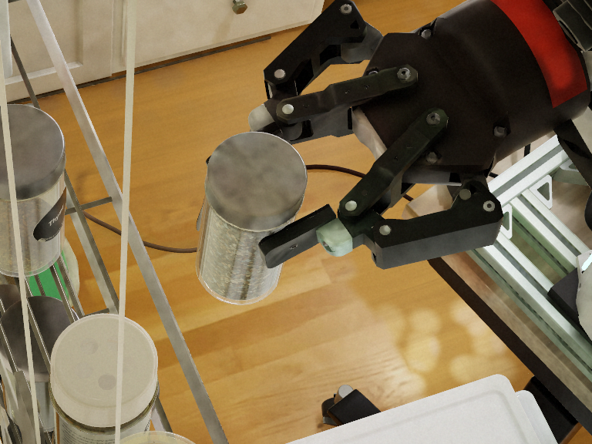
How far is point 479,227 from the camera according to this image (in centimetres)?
57.2

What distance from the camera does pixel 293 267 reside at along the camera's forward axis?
258.2cm

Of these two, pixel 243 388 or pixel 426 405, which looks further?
pixel 243 388

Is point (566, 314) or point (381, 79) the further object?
point (566, 314)

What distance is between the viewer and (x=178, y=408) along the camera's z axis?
2394 mm

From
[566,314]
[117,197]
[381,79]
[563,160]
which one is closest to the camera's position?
[381,79]

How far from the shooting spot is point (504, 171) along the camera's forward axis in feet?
5.47

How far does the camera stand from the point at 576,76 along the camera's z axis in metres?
0.59

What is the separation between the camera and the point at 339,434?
4.505 feet

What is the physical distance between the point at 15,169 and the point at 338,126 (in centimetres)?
15.2

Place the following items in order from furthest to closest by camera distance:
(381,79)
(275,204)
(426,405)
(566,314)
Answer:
(566,314) > (426,405) > (381,79) > (275,204)

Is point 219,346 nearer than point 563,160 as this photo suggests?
No

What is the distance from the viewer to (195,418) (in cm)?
238.8

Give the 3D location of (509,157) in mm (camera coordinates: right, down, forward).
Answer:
(285, -86, 1724)

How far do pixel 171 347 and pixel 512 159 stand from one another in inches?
37.71

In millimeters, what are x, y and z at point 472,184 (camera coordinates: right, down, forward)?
(79, -17, 579)

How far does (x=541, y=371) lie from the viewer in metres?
1.65

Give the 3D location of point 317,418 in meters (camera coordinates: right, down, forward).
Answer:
(0.040, 0.370, 2.421)

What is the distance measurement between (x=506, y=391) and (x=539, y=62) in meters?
0.89

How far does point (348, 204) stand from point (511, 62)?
98 millimetres

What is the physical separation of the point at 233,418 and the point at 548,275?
0.93 meters

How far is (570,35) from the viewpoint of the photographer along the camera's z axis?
536 mm

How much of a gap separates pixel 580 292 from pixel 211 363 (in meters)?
1.04
